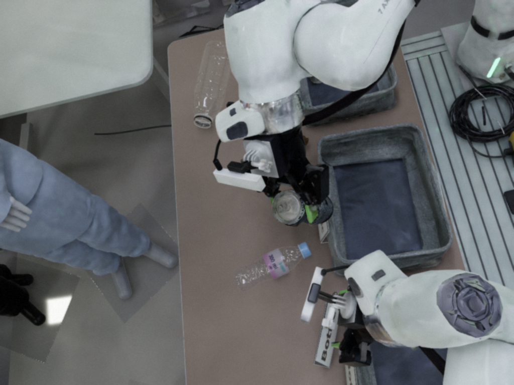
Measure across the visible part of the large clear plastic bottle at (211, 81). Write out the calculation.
Actual span ~ 22.4 cm
Opposite edges: (201, 127), (221, 41)
Span in pixels = sqrt((221 - 201)**2 + (127 - 41)**2) = 88 px
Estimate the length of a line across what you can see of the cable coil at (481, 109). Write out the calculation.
Actual span ~ 14.9 cm
Opposite edges: (481, 85), (481, 143)
Span in pixels = 143 - 85 = 58 px
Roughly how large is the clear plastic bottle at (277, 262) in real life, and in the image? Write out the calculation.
Actual span ~ 15.2 cm
Opposite edges: (235, 282), (301, 251)
Span in pixels = sqrt((301 - 235)**2 + (282 - 251)**2) = 73 px
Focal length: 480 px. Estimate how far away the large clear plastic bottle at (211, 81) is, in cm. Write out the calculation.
Depth = focal length * actual span / span in pixels = 480 * 22.4 / 88 = 122.2 cm
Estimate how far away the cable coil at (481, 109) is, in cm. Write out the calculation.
Depth = focal length * actual span / span in pixels = 480 * 14.9 / 58 = 123.3 cm
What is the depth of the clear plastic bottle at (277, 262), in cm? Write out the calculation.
Depth = focal length * actual span / span in pixels = 480 * 15.2 / 73 = 99.9 cm
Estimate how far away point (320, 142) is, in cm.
100.3
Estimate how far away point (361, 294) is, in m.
0.65
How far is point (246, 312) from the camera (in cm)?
101.5
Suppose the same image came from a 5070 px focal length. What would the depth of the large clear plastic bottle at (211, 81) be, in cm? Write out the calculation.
Depth = focal length * actual span / span in pixels = 5070 * 22.4 / 88 = 1290.5 cm
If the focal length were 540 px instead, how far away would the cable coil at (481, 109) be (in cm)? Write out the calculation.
Depth = focal length * actual span / span in pixels = 540 * 14.9 / 58 = 138.7 cm
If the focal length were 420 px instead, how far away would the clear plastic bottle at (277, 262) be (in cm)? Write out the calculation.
Depth = focal length * actual span / span in pixels = 420 * 15.2 / 73 = 87.5 cm
